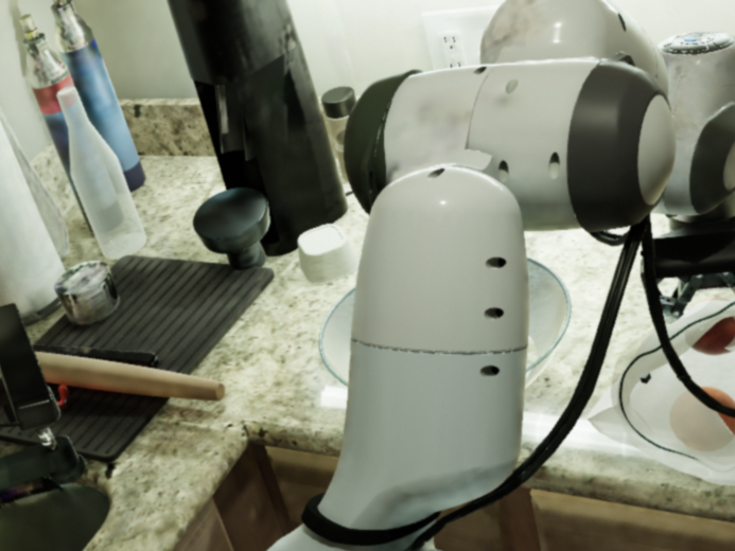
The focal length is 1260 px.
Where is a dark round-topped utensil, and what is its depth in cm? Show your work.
Location: (242, 215)
Edges: (231, 188), (231, 268)
Span in pixels = 268 - 188 = 80 px
Physical span ≈ 11.6 cm
Distance = focal length × physical span / span in pixels = 1260 × 11.6 / 80 = 182.7 cm
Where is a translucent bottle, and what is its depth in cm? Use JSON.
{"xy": [104, 188], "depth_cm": 192.5}
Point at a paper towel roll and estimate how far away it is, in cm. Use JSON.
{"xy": [15, 243], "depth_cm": 185.3}
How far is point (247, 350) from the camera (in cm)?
170.2
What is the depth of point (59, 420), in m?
1.68
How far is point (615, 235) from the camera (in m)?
0.96
